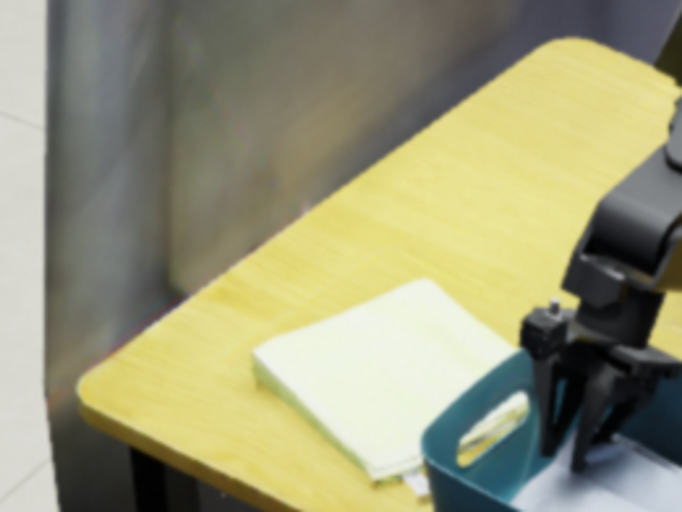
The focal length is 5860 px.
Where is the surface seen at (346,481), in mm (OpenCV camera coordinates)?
(4, 168, 4363)

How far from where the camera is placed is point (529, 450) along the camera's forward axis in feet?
14.161

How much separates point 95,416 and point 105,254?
0.124 meters

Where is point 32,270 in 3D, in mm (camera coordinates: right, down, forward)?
(-307, 14, 5849)

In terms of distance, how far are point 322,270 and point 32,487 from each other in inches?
41.54

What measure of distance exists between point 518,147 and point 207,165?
0.294 metres

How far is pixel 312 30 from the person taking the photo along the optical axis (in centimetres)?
455.0

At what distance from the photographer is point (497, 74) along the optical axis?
4.816 metres

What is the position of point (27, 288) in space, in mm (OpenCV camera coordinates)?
(-310, 32, 5825)

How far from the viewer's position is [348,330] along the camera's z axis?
14.709 ft

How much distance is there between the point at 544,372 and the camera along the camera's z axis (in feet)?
13.823

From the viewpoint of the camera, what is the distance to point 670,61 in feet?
14.257

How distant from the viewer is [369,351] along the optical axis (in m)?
4.462

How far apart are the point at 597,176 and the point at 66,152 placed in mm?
511

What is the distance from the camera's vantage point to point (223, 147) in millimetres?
4533

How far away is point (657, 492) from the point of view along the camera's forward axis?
13.838 ft
